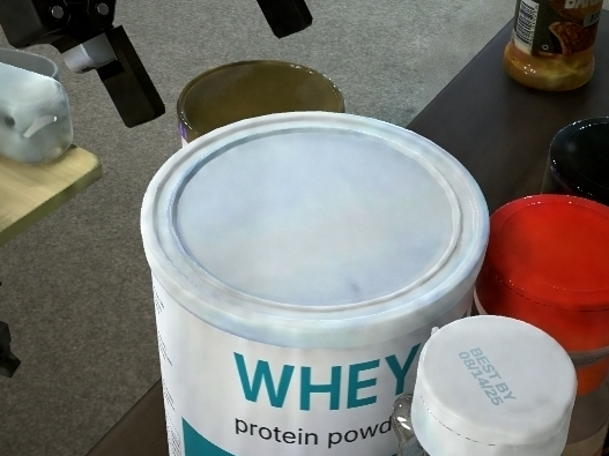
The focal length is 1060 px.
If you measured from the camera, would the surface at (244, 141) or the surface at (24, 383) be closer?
The surface at (244, 141).
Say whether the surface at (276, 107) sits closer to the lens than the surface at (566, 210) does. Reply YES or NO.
NO.
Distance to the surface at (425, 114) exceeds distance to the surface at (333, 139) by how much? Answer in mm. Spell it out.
Two hundred sixty-five millimetres.
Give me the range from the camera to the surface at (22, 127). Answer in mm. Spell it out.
One thousand one hundred thirty-four millimetres.
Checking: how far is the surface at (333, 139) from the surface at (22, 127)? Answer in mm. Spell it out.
Eight hundred forty-eight millimetres.
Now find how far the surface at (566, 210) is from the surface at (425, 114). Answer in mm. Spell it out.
Two hundred eighty-five millimetres.
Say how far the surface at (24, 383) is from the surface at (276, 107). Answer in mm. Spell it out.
One thousand four hundred ninety-three millimetres.
